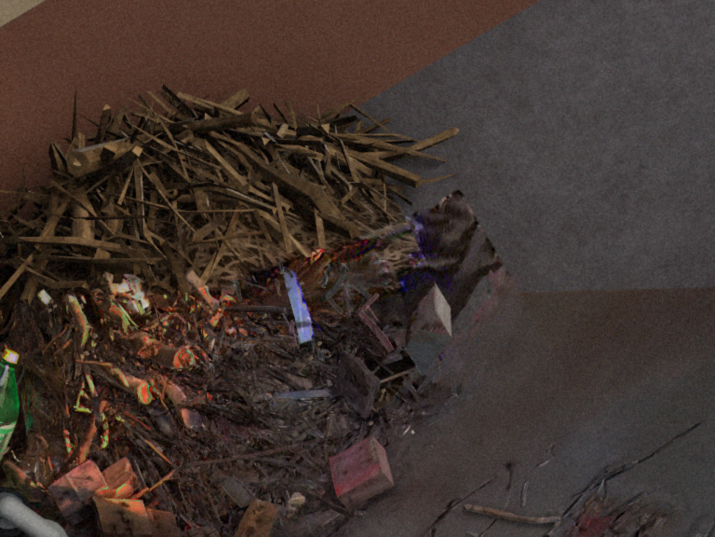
How far back from the lens is the wood billet at 75,493 in metres? Leave out the unit.
4.28
Is it the spot at 9,172 or the bluish-white strip at 295,290 that's farther from the camera?
spot at 9,172
Let me know the depth of the spot at 121,416. (in metres) Leave out the unit.
4.55
What depth does the camera see the spot at 137,502 at in metres? Leave out the unit.
4.29
Need to know how much deeper the spot at 519,179 is than the spot at 667,393. (in metres) Leave out the unit.
0.63
Find the distance between the spot at 414,443 and the camera. (in metres) Leave out the unit.
4.34
